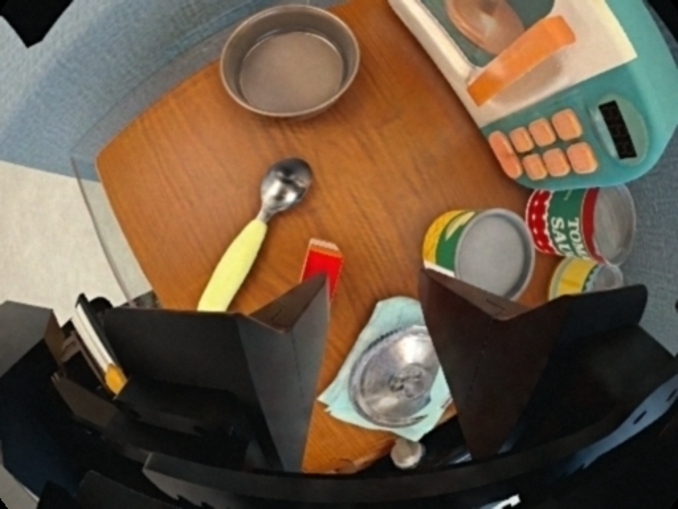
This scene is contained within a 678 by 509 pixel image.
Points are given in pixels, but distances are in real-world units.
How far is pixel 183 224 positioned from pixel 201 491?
20.8 cm

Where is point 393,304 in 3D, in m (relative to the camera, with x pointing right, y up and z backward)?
(0.041, -0.037, -0.208)

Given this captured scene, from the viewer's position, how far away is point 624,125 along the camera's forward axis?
79 mm

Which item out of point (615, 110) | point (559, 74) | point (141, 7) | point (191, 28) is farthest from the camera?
point (191, 28)

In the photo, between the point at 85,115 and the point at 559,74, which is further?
the point at 85,115

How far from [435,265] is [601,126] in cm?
14.1

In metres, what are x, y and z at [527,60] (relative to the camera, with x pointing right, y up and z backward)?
(0.097, 0.100, -0.101)

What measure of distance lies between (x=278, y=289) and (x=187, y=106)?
0.163 meters

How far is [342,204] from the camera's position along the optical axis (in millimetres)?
205

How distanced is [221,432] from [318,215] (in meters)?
0.178

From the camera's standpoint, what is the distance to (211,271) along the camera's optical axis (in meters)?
0.203

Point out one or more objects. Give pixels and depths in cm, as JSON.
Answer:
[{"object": "folded light blue cloth", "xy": [411, 312], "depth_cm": 21.4}, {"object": "silver saucepan lid", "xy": [384, 369], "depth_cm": 20.8}, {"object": "yellow-green handled scoop", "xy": [289, 176], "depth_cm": 18.5}]

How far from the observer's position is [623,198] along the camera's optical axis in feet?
0.475

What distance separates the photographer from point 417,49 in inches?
7.58

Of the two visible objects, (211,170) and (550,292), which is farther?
(550,292)

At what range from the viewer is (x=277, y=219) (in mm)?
203

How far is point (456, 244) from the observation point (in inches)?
6.34

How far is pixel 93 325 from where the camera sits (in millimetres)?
201
